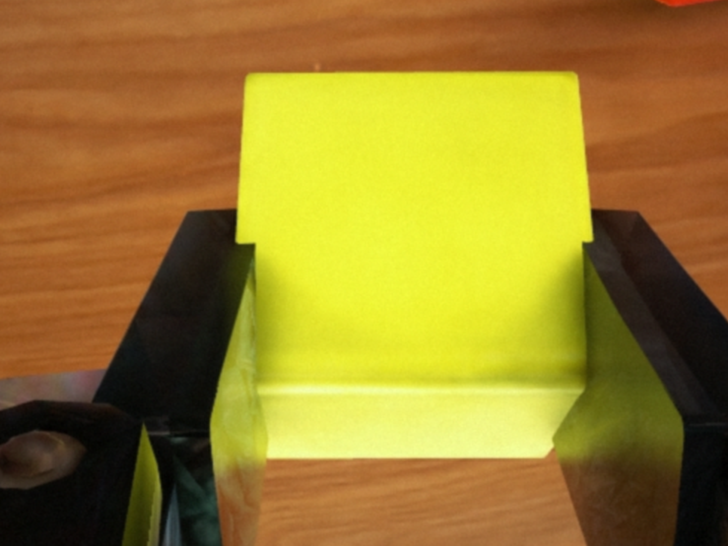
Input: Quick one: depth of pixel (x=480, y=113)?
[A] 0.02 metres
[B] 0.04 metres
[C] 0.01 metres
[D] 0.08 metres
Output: D
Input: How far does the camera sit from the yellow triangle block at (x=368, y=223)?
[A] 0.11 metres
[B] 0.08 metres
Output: B
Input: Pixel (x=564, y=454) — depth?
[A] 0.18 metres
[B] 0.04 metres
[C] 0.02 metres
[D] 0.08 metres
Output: D
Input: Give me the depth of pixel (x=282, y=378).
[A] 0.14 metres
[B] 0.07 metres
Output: B
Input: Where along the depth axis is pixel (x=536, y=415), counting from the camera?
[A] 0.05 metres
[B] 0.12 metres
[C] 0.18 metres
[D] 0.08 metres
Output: D
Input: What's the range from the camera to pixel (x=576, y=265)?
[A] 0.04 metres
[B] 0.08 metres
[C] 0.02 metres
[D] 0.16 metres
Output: B
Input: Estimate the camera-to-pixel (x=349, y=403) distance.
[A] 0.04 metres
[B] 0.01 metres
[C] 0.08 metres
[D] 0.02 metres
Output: C
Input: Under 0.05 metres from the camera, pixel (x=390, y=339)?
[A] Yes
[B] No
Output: B
